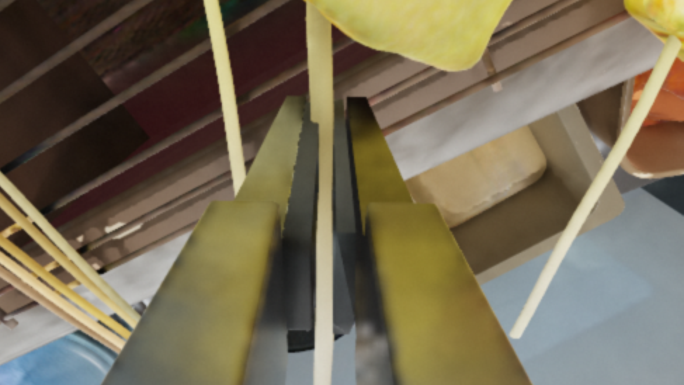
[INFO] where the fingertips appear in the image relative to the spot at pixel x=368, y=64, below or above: below
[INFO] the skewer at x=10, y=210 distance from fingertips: 13.5 cm
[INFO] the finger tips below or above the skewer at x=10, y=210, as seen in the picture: above
